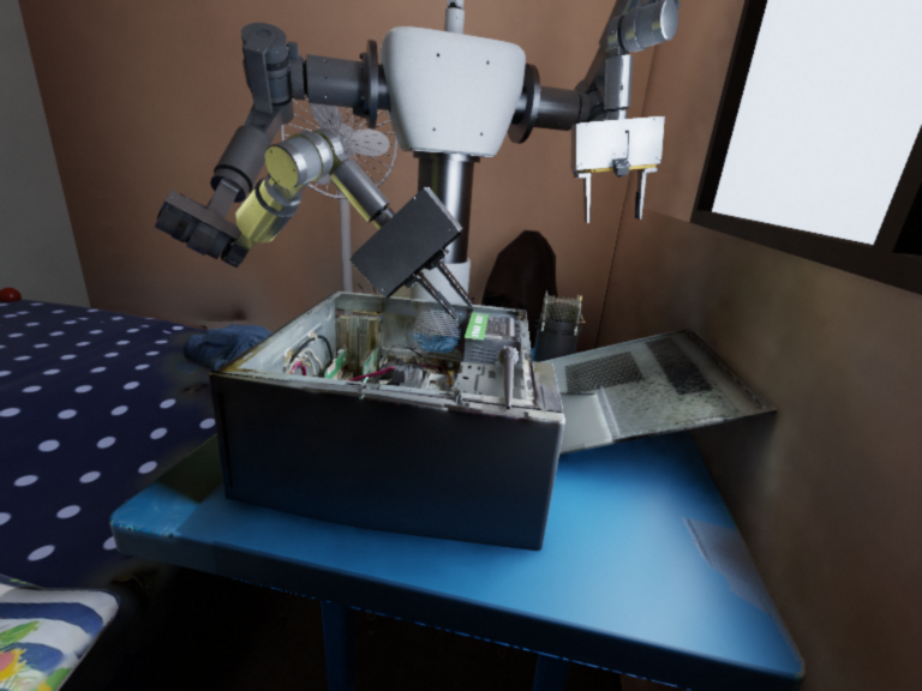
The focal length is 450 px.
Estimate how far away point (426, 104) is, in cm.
97.1
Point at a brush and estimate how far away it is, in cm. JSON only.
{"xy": [508, 354], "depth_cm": 58.7}
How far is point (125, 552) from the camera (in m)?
0.523
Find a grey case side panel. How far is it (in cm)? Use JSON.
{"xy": [591, 394], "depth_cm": 77.6}
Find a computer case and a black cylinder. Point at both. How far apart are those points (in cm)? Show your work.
Computer case: pixel (383, 431), depth ≈ 47.3 cm
Black cylinder: pixel (555, 337), depth ≈ 99.1 cm
Offset across the image ≈ 30.9 cm
Depth offset = 99.1 - 47.3 = 51.8 cm
Straight-line distance = √(offset across the image² + depth offset²) = √(30.9² + 51.8²) = 60.3 cm
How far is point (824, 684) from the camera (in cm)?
43.6
